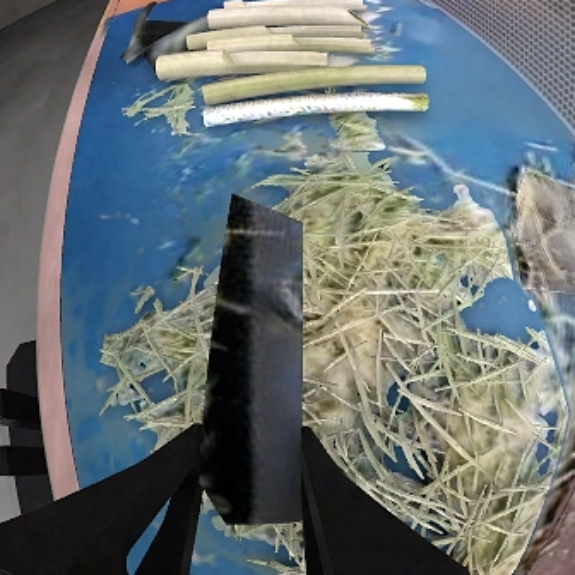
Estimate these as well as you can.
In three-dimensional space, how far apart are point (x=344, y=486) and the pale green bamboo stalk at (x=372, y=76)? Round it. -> 0.36 m
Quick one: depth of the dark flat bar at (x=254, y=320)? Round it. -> 0.12 m
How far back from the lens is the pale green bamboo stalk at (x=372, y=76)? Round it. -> 0.30 m
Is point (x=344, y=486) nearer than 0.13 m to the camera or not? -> Yes
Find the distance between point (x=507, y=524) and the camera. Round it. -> 0.15 m
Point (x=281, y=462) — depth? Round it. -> 0.10 m
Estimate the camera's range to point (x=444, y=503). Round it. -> 0.16 m
